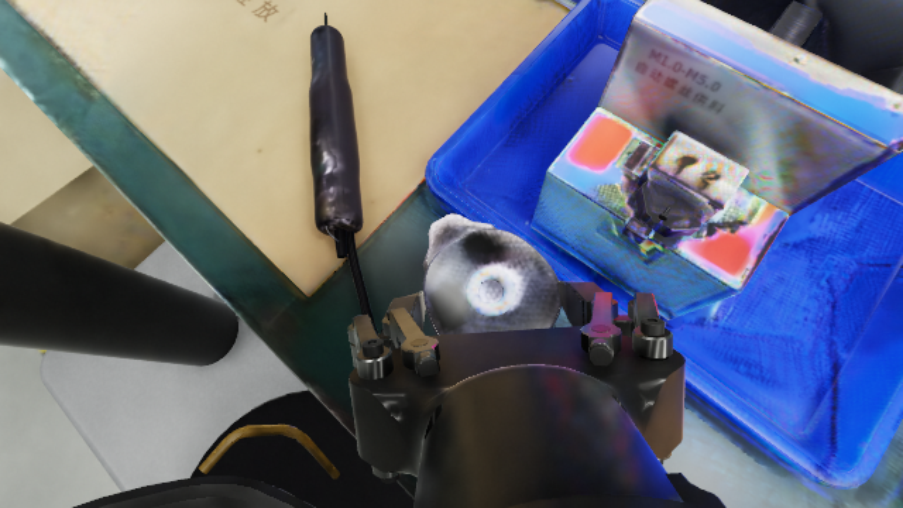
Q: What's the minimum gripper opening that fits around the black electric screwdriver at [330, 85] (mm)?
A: 36 mm
